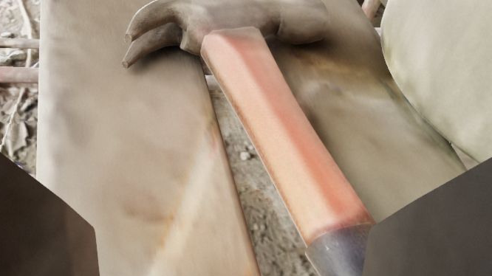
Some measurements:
To grab the surface at (x=151, y=253), do I steer left or right? -> left
With respect to the gripper, is the surface at (x=176, y=232) located on the left or on the right? -> left
For this frame, decide whether the end effector is aligned with the surface at (x=469, y=74) to within 2 inches. Write 1 for yes and 0 for no. -> 0
